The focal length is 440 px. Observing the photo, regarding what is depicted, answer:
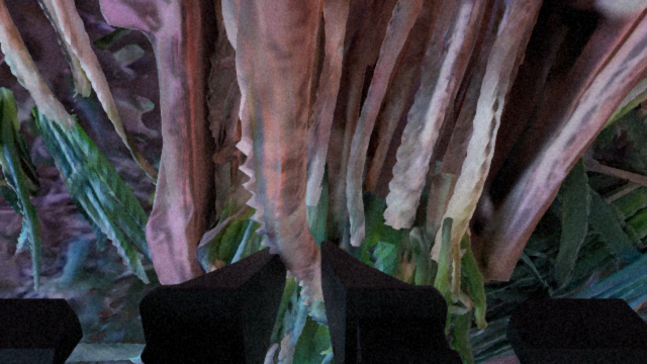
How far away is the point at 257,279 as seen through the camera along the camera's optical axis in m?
0.142

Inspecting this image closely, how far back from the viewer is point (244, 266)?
14.9cm

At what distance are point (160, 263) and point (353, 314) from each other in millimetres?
235

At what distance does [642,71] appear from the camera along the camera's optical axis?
0.256 metres

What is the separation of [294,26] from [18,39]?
1.658 feet

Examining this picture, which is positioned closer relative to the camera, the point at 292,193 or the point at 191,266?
the point at 292,193

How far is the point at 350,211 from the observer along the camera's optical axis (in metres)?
0.346

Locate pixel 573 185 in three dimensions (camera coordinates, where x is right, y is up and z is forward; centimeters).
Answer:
(35.4, -0.5, 62.7)

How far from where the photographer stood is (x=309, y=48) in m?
0.072

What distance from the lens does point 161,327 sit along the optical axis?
0.128 metres

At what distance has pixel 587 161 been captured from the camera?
2.195 ft

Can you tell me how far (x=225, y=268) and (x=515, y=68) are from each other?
0.273 metres

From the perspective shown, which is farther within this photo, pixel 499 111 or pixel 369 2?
pixel 499 111

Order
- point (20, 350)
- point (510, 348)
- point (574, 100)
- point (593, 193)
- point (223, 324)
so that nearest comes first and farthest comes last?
point (20, 350), point (223, 324), point (574, 100), point (593, 193), point (510, 348)

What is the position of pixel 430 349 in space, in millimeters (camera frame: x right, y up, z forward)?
(27, -42, 111)

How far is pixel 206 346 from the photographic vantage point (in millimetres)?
124

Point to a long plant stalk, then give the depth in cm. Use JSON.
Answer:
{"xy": [284, 62], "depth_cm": 7.1}

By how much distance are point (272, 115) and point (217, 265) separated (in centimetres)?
26.7
